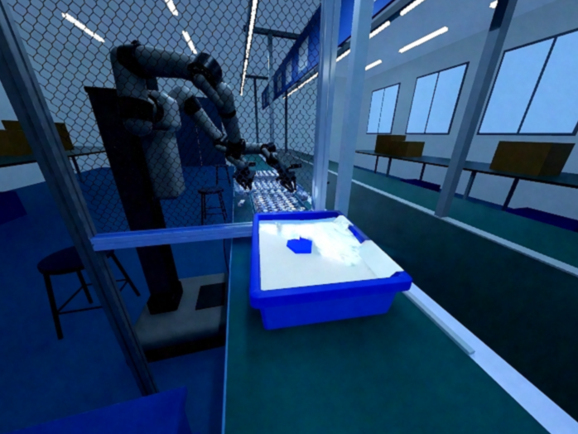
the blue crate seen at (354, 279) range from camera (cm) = 43
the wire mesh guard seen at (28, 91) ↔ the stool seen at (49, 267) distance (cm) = 104
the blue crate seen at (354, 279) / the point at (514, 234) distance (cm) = 88
